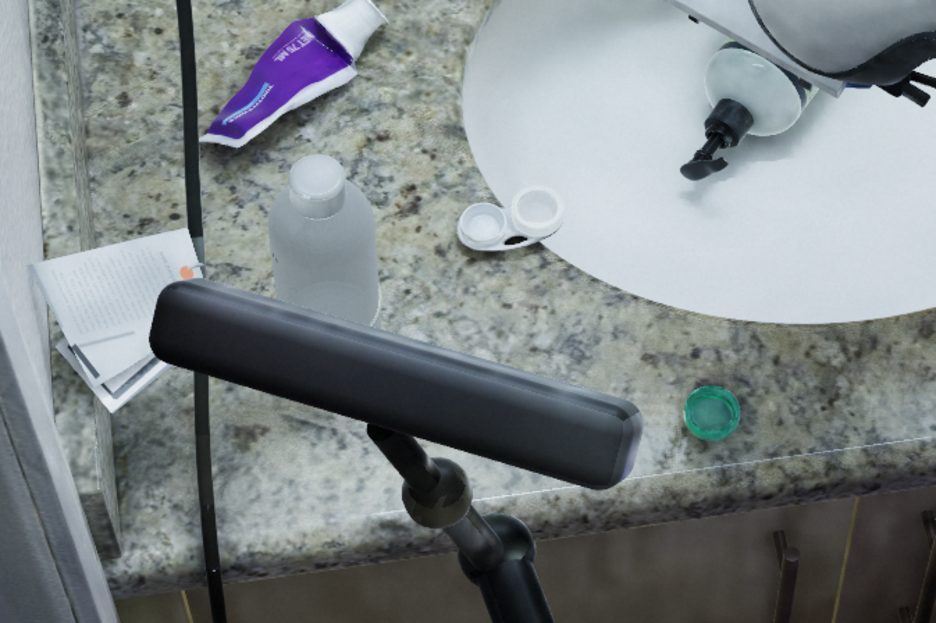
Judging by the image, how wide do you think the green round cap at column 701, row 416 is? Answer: Probably around 0.03 m.
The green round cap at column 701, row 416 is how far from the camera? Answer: The camera is 1.53 m from the green round cap at column 701, row 416.
